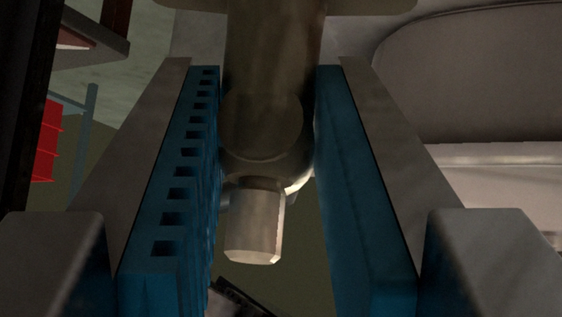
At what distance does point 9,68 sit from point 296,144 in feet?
1.741

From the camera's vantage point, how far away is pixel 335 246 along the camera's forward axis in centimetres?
6.2

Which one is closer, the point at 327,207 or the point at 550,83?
the point at 327,207

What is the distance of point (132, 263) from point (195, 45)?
0.294m

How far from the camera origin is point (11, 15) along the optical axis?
0.555 m

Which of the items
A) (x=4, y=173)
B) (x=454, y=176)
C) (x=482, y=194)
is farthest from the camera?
(x=4, y=173)

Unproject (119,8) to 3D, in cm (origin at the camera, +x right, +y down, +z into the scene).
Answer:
(-24.3, -22.5, 95.0)

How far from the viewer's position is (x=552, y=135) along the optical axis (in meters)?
0.188

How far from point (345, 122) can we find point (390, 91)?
163mm

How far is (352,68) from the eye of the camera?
81 millimetres

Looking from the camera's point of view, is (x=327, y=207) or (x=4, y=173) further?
(x=4, y=173)

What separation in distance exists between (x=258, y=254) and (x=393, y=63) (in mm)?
166

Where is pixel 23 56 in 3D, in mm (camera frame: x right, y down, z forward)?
(-222, -88, 542)

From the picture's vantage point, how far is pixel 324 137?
7.3 centimetres

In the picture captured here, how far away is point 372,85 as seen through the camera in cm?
7.5

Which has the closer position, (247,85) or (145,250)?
(145,250)

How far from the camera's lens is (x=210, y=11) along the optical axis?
9.5 centimetres

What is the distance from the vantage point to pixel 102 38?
2.977 ft

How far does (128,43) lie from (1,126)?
445 mm

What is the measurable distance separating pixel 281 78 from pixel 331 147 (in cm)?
1.7

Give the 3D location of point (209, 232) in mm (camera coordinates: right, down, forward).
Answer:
(-8, 8, 68)

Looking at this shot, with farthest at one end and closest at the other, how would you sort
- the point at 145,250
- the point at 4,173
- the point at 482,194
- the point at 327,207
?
the point at 4,173 > the point at 482,194 > the point at 327,207 > the point at 145,250

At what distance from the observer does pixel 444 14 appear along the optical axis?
22.3cm
